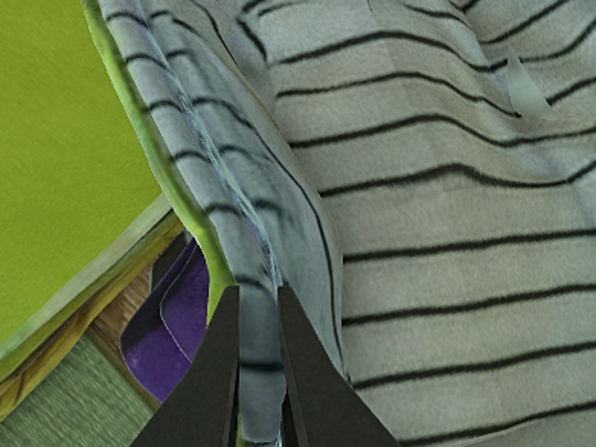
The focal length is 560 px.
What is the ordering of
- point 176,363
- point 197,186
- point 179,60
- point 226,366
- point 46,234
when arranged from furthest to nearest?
point 46,234
point 176,363
point 179,60
point 197,186
point 226,366

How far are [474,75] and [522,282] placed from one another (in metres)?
0.087

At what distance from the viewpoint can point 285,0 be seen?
211 millimetres

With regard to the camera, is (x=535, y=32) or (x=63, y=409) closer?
(x=535, y=32)

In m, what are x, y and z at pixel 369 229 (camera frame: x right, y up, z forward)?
(0.023, -0.002, 0.186)

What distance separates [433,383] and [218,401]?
0.364 feet

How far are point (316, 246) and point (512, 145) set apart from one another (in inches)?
4.24

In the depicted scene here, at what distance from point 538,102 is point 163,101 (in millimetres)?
153

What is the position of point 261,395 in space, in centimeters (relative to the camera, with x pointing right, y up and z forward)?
(-0.8, -3.6, 12.0)

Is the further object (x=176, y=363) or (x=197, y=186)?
(x=176, y=363)

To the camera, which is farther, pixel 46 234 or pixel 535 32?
pixel 46 234

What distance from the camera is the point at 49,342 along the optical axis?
0.307 m

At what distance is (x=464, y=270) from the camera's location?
0.630 feet

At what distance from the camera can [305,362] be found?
102mm

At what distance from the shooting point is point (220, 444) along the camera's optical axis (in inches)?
3.21

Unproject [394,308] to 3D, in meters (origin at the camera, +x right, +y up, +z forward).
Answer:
(0.030, -0.027, 0.185)

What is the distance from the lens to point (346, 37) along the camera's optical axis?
0.667ft

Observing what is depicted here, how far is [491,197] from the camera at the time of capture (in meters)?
0.201

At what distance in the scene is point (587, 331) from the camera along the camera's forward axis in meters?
0.210

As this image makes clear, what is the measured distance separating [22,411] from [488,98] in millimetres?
297

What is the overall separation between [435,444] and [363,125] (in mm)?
105

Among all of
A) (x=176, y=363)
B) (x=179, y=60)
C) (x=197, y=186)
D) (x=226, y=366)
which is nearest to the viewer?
(x=226, y=366)

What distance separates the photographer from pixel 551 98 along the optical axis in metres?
0.232
